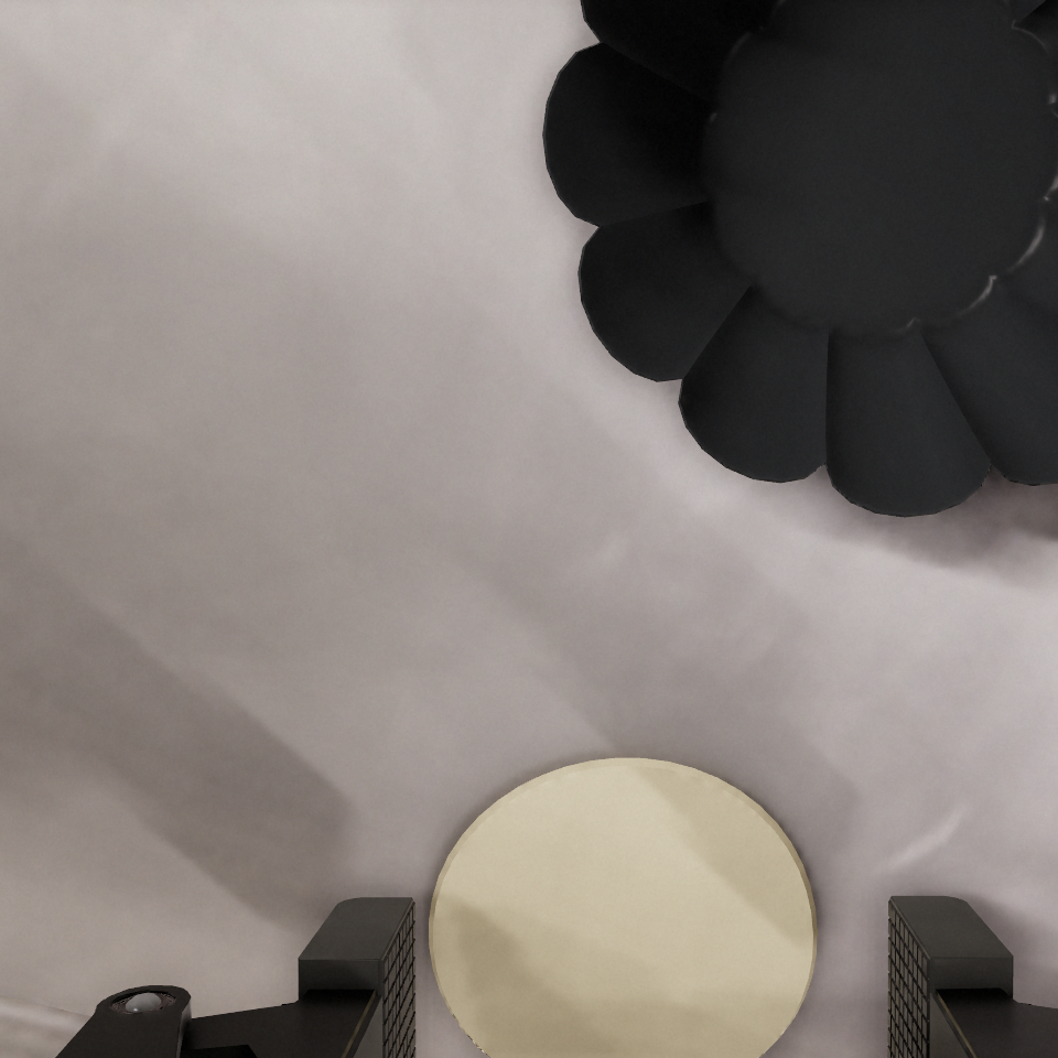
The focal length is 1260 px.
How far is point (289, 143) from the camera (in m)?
0.126
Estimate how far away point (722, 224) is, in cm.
12.7
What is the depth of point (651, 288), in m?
0.118
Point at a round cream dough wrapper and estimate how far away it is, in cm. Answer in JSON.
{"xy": [525, 947], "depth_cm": 14.4}
